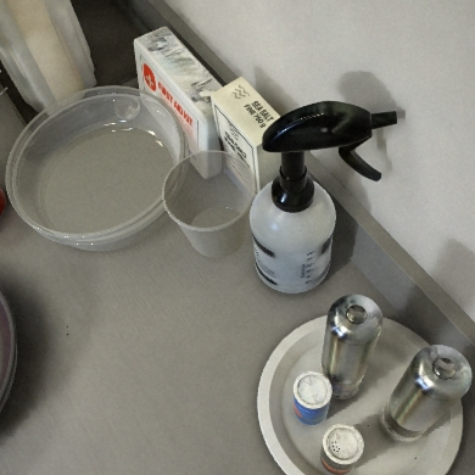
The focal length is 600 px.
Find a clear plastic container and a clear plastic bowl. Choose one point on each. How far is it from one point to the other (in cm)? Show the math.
Clear plastic container: pixel (210, 208), depth: about 86.6 cm
Clear plastic bowl: pixel (99, 137), depth: about 93.3 cm
Offset across the image: about 20.7 cm
Depth offset = 93.3 - 86.6 = 6.7 cm
Straight-line distance = sqrt(offset across the image^2 + depth offset^2) = sqrt(20.7^2 + 6.7^2) = 21.8 cm
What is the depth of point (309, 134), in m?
0.547
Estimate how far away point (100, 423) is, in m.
0.754
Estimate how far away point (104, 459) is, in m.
0.733
